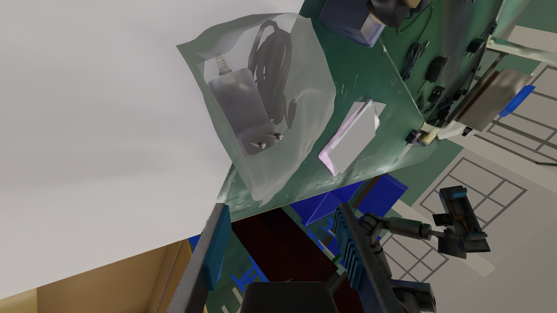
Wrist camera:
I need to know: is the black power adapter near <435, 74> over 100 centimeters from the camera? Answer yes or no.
no
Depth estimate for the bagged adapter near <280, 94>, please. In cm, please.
14.5
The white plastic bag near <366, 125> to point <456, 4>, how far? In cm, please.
34.8
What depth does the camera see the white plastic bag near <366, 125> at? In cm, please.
43.1
